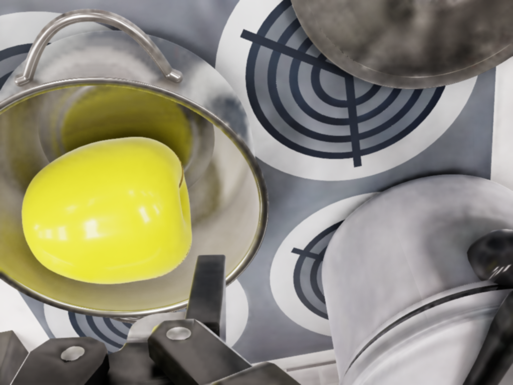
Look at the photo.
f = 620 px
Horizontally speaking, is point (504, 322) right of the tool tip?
Yep.
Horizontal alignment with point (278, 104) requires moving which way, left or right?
Left.
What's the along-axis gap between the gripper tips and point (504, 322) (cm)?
4.4 centimetres.
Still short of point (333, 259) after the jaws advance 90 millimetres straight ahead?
Yep.
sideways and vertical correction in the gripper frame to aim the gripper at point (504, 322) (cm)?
Right by 6.0 centimetres, down by 4.1 centimetres.
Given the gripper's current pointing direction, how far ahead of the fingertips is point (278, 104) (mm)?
121 millimetres.
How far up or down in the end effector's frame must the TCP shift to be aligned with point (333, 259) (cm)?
Down by 5.5 centimetres.
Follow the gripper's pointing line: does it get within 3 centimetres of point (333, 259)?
Nope.
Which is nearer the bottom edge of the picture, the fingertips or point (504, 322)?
Point (504, 322).
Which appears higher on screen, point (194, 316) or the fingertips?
The fingertips.
